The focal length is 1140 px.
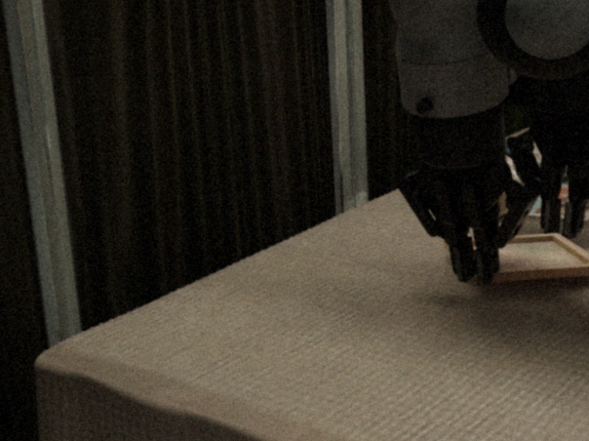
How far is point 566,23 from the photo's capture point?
768 mm

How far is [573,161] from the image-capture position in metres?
1.13

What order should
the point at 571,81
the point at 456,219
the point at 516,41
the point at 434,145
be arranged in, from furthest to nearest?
the point at 571,81 > the point at 456,219 > the point at 434,145 > the point at 516,41

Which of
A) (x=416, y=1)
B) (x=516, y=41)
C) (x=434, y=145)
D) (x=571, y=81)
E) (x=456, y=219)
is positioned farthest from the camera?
(x=571, y=81)

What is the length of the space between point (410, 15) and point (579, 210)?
0.35 meters

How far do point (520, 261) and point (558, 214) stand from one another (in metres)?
0.11

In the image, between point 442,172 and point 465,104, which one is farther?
point 442,172

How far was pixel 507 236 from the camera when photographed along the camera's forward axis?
0.96m

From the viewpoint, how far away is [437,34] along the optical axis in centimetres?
88.5

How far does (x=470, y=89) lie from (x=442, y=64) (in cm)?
3.1

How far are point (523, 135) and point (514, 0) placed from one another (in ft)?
1.36

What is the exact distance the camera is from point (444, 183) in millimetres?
971

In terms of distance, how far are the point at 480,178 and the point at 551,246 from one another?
0.21 metres

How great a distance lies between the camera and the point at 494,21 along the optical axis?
0.79 m

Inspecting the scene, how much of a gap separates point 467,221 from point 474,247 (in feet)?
0.41

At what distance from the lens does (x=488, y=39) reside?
0.81m

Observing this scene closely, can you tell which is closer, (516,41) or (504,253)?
(516,41)

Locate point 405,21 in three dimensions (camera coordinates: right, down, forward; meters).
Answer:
(0.087, -0.156, 0.895)

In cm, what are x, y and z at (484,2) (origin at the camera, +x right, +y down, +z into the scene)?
(13.3, -15.2, 79.4)

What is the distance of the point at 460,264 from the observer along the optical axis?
3.322ft

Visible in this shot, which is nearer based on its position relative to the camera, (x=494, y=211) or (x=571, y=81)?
(x=494, y=211)

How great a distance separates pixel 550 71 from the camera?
800 millimetres

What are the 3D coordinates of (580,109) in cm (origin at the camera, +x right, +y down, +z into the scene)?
(27.8, -10.8, 110.5)
